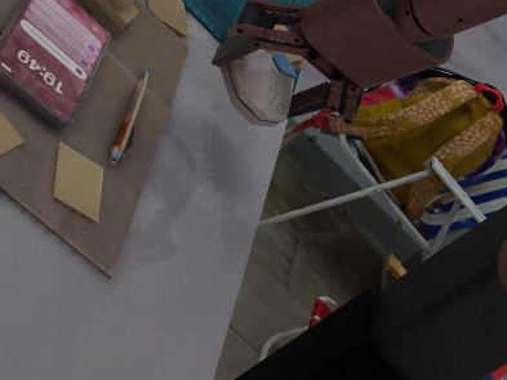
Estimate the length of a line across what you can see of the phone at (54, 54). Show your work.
Actual size ≈ 7.6 cm
Endpoints: (8, 24), (91, 79)
Apparent size = sqrt((91 - 8)^2 + (79 - 24)^2) = 100 px
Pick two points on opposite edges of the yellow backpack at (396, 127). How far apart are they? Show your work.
Actual size ≈ 57.5 cm
Endpoints: (287, 132), (503, 124)
Apparent size = sqrt((503 - 287)^2 + (132 - 124)^2) = 216 px
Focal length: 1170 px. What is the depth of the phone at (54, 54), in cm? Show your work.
Depth = focal length * actual size / apparent size = 1170 * 7.6 / 100 = 88.9 cm
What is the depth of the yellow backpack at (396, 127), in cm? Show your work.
Depth = focal length * actual size / apparent size = 1170 * 57.5 / 216 = 311.5 cm
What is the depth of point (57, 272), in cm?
74.7
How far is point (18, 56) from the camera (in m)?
0.83
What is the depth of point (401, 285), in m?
1.44
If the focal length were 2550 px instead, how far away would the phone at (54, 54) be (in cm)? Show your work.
Depth = focal length * actual size / apparent size = 2550 * 7.6 / 100 = 193.8 cm
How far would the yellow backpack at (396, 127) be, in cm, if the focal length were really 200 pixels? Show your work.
Depth = focal length * actual size / apparent size = 200 * 57.5 / 216 = 53.2 cm
